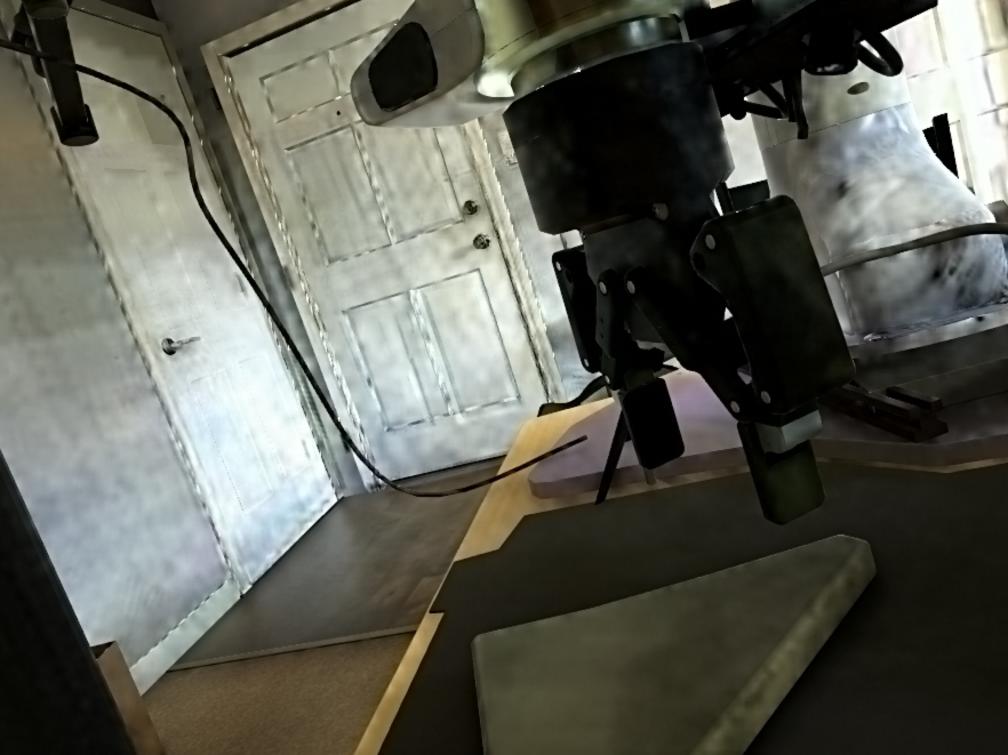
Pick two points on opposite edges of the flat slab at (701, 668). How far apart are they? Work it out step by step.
Real size ≈ 13.7 cm
Edges: (481, 730), (831, 633)
Size in pixels = √((831 − 481)² + (730 − 633)²) = 363 px
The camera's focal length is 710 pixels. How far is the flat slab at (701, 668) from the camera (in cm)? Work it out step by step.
Distance = focal length × real size ÷ size in pixels = 710 × 13.7 ÷ 363 = 26.8 cm
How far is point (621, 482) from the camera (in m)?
0.50
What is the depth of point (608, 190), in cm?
23.2
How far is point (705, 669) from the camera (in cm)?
25.7
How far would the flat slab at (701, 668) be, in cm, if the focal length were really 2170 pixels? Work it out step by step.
Distance = focal length × real size ÷ size in pixels = 2170 × 13.7 ÷ 363 = 81.9 cm
